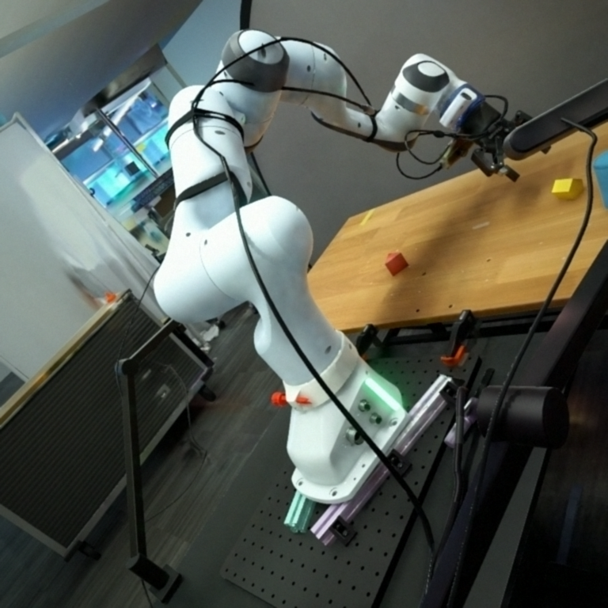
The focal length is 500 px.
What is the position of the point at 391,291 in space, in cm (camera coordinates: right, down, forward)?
(20.4, -2.9, 116.6)

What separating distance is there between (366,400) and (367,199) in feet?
4.36

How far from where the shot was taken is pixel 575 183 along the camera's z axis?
3.190ft

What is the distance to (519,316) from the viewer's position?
75.70 inches

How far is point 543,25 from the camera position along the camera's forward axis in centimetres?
124.7

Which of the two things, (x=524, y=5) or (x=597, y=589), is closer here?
(x=597, y=589)

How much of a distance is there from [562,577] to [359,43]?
5.031 ft

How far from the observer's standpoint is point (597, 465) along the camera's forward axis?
1.32 metres

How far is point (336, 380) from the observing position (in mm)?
715

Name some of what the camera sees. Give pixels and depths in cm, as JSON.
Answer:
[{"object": "yellow block", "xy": [568, 188], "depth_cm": 97.0}]

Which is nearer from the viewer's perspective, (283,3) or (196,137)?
(196,137)

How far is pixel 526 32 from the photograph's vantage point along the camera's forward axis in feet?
4.19

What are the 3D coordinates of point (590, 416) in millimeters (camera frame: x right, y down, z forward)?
(825, 323, 1442)

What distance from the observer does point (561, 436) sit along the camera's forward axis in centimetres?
31.0

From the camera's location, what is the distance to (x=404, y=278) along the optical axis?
46.32 inches

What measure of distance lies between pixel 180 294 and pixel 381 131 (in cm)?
61.5

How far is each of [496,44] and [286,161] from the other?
36.03 inches

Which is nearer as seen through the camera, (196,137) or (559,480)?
(196,137)
